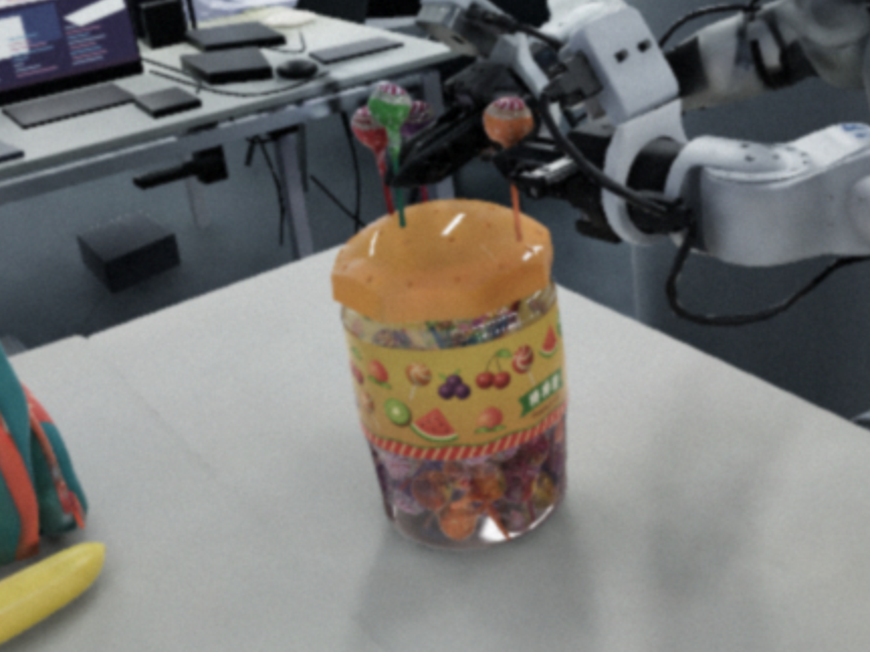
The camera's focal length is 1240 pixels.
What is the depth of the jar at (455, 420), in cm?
84.3
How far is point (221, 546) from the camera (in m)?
0.893
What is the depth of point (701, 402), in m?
1.016
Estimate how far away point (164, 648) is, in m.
0.794
